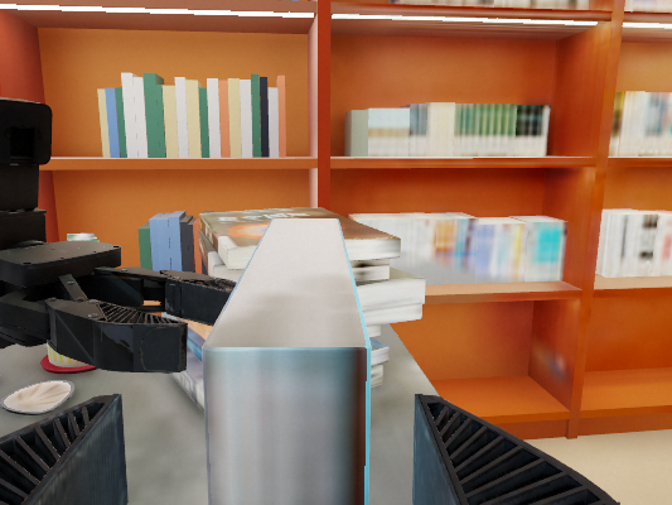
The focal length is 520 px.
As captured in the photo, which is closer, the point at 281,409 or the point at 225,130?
the point at 281,409

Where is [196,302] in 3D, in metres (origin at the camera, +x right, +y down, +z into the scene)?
(-0.092, 0.033, 0.339)

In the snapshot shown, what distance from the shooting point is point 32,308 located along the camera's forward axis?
28.7cm

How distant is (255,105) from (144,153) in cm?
36.0

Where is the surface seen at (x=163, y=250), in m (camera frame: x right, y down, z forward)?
(-0.536, -0.006, 1.604)

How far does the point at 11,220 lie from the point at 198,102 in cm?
126.9

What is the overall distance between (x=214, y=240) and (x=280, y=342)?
470 millimetres

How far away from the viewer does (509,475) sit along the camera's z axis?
8.5 cm

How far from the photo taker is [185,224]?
5.257 ft

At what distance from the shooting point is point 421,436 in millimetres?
105

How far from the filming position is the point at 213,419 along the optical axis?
0.084 meters

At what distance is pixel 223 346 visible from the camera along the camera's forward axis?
3.25 inches

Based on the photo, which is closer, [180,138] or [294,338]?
[294,338]

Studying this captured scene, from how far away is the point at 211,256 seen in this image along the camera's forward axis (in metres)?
0.521

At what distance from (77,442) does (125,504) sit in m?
0.030

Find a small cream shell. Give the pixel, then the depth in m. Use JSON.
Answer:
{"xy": [53, 389], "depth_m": 0.524}

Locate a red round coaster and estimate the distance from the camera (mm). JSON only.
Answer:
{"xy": [44, 361], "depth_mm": 594}

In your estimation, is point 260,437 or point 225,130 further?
point 225,130

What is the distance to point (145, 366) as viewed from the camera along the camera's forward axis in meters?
0.264
